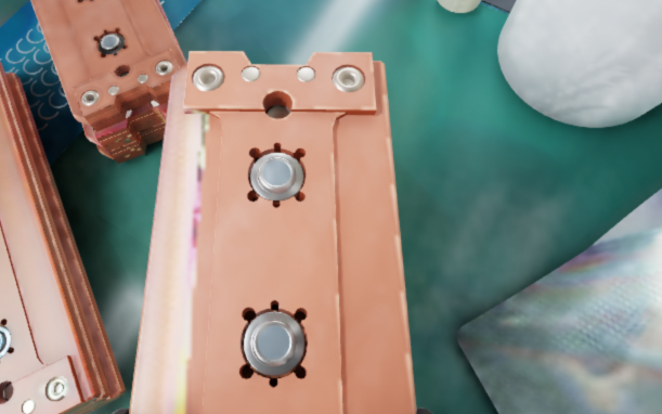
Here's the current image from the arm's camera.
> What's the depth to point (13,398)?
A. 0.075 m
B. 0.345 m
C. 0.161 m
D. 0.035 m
C.
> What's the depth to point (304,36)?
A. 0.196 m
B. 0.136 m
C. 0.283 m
C.
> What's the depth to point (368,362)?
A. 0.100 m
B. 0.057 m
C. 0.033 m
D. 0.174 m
A.
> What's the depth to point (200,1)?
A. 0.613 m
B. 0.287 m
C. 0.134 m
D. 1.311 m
B.
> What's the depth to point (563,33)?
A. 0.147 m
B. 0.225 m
B.
